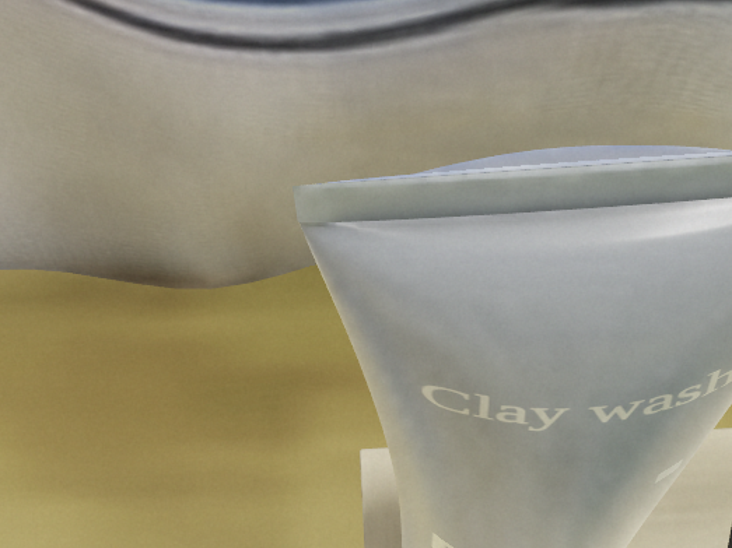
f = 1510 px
### Depth of the point at (x=308, y=456) from the viewer?
It's 0.369 m away.

### Compute the depth difference, the point at (x=30, y=322) minus the grey-blue cleanser tube seen at (x=580, y=270).
My estimate is 0.269 m.

### Which one is closer up, the point at (x=717, y=385) or the point at (x=354, y=76)?
I'd say the point at (x=717, y=385).

### Length of the straight line joining the grey-blue cleanser tube seen at (x=580, y=270) and the point at (x=354, y=76)?
Straight line: 0.170 m.

